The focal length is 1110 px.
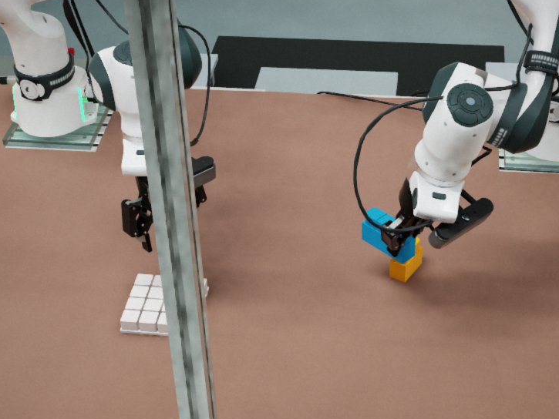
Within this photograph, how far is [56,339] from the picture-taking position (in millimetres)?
1862

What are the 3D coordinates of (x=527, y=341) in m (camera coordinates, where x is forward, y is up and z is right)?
(1.815, -0.217, 0.406)

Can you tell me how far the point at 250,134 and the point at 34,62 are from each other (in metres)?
0.47

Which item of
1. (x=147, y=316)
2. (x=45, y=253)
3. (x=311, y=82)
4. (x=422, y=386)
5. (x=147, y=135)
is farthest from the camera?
(x=311, y=82)

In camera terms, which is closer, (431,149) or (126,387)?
(431,149)

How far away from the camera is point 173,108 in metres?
1.11

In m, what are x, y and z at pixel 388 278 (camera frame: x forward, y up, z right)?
(1.956, -0.122, 0.192)

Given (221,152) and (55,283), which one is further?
(221,152)

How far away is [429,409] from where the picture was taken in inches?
67.09

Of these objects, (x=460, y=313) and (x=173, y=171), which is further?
(x=460, y=313)

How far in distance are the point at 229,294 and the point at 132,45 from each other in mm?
919

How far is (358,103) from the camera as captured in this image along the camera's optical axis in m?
2.43

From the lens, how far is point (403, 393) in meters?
1.73

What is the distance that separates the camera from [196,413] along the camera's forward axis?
4.579 feet

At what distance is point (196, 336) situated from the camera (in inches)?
51.10

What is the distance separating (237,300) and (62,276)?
0.33m

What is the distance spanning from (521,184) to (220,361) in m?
0.74

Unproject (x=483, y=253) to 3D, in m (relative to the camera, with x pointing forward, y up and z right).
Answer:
(2.001, -0.080, 0.369)

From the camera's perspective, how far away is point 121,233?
2088 mm

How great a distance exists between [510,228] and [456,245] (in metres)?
0.12

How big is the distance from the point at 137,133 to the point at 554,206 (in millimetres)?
845

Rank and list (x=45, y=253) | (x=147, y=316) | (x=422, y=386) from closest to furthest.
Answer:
(x=422, y=386)
(x=147, y=316)
(x=45, y=253)

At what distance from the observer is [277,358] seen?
5.923 ft
